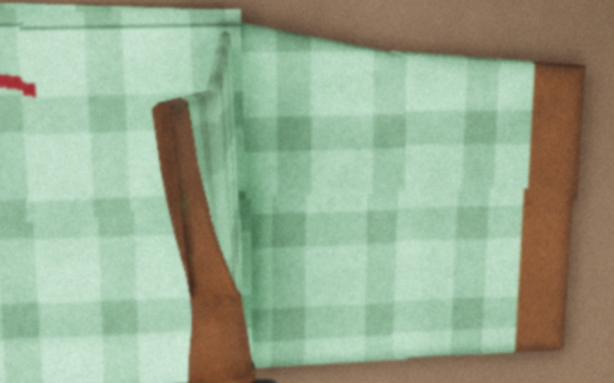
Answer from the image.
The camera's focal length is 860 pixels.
Of the pair the surface at [482, 304] and the surface at [108, 111], the one farther out is the surface at [482, 304].
The camera sees the folded checked cloth at [29, 276] at a depth of 13 inches.
Measured in 3D, the distance from the surface at [186, 112] to the folded checked cloth at [29, 276] is 7 inches.
Looking through the camera, the surface at [370, 21] is about 14 inches away.
In camera coordinates, the surface at [186, 112] has a depth of 8 inches.
The estimated depth of the surface at [605, 159] from the camera is 15 inches.
